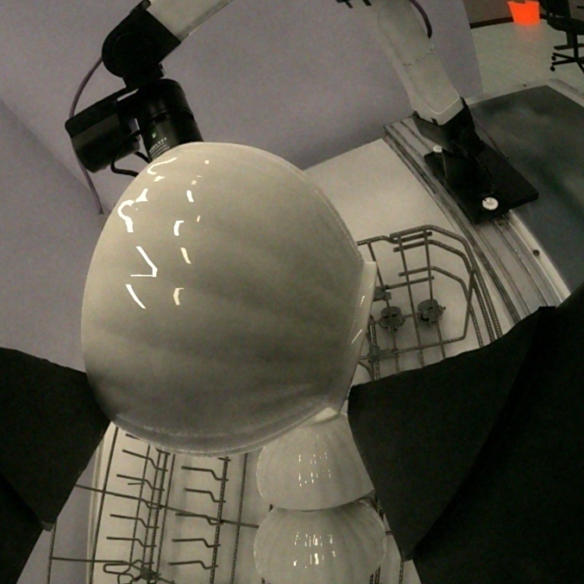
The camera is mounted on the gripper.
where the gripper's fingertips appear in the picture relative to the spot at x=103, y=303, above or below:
below
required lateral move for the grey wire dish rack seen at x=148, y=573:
left
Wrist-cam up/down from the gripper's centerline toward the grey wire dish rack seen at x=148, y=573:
down
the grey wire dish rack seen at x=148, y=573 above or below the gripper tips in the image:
below
